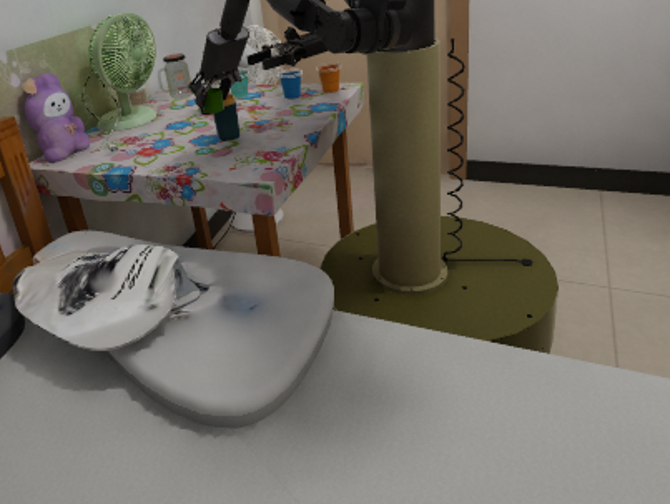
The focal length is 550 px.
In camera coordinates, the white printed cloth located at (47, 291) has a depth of 1.07m.
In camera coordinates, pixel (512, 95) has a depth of 2.42m.
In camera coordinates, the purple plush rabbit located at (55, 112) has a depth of 1.32m.
